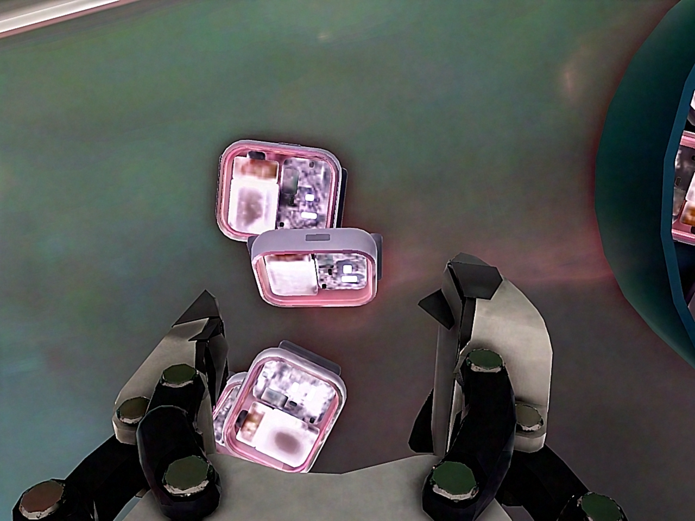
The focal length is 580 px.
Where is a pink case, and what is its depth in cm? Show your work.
Position in the image: (315, 267)
Edge pixels: (253, 268), (382, 266)
Span in pixels = sqrt((382 - 253)^2 + (268 - 266)^2) = 129 px
Real span ≈ 4.9 cm
Depth = focal length * real span / span in pixels = 580 * 4.9 / 129 = 22.0 cm
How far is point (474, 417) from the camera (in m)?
0.104
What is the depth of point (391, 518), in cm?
9.1
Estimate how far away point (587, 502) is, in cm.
10.4
